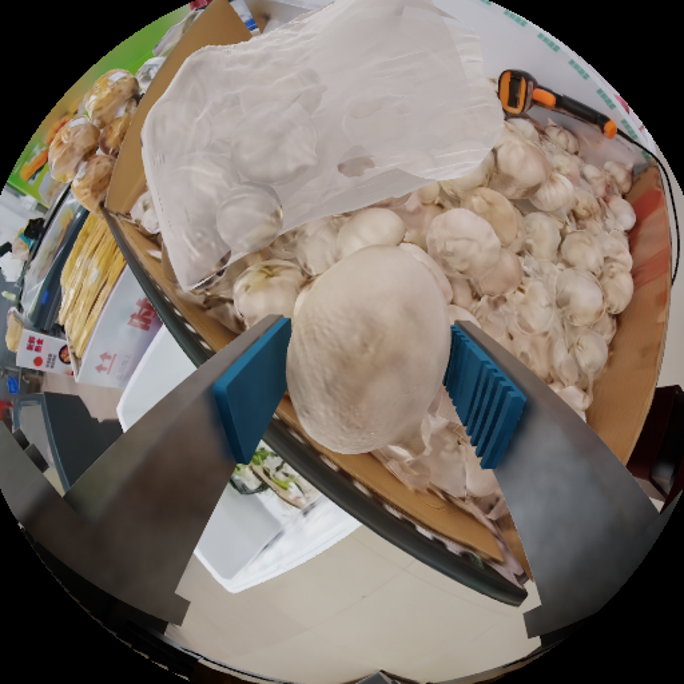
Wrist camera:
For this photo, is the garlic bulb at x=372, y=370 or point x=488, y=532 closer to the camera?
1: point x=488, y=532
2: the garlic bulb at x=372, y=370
2

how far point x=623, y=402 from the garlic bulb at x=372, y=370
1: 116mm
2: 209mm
2

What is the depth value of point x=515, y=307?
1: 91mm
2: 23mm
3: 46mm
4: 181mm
4

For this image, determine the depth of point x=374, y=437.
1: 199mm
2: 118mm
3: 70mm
3

